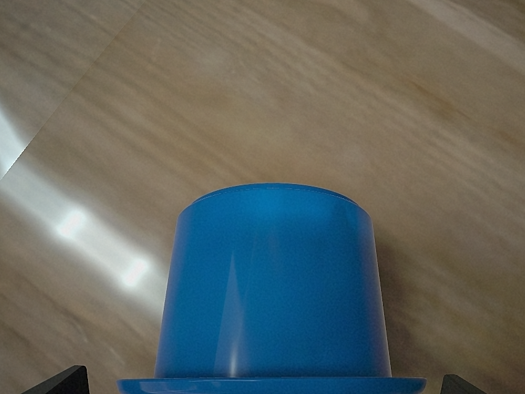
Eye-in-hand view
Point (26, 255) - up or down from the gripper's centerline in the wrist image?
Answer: up
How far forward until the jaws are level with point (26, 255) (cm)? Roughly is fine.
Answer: around 5 cm
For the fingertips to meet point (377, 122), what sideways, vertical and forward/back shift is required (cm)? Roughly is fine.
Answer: right: 4 cm, up: 6 cm and forward: 8 cm
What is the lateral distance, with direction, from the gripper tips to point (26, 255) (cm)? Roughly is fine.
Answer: left: 9 cm
